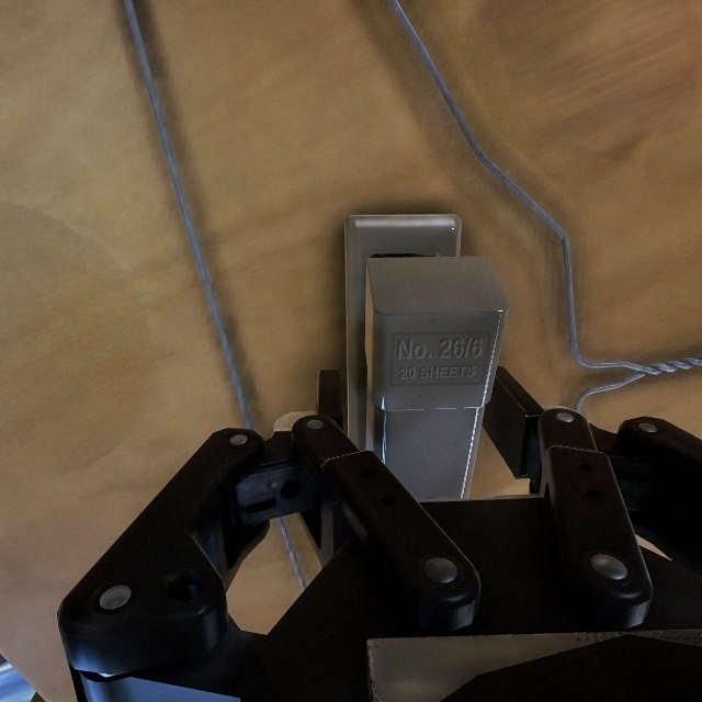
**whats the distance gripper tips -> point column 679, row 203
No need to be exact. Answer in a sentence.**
The distance from the fingertips to point column 679, row 203 is 0.11 meters.

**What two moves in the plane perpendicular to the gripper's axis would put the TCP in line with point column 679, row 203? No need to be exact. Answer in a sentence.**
In the tool frame, pointing the fingers straight at point column 679, row 203 calls for a shift of 0.10 meters to the right and 0.06 meters up.

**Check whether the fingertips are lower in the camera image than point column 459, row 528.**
No.

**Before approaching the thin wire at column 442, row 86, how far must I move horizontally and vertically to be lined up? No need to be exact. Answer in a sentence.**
To face the thin wire at column 442, row 86 head-on, the hand should translate 0.01 meters to the right and 0.10 meters up.

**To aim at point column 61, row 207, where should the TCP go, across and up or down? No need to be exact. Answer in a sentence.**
Depth aside, aligning with point column 61, row 207 needs a move of 0.11 meters to the left and 0.06 meters up.

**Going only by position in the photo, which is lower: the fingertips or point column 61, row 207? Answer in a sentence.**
In the photo, the fingertips appear lower than point column 61, row 207.

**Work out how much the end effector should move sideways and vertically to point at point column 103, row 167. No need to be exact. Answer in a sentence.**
In its own frame, the gripper should go toward point column 103, row 167 by 0.10 meters to the left and 0.07 meters up.

